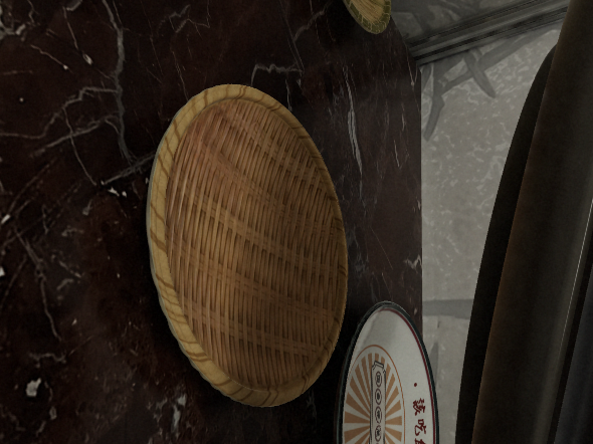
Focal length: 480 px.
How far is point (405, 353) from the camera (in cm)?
44.9
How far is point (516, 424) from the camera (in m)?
0.062
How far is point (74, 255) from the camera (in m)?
0.195
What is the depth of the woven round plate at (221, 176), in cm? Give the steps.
Real span ≈ 16.9 cm
Edge pixels: (230, 84), (263, 406)
Apparent span = √((263 − 230)² + (406 − 84)²) = 324 px
Distance from the camera = focal length × real span / apparent span = 480 × 16.9 / 324 = 25.0 cm
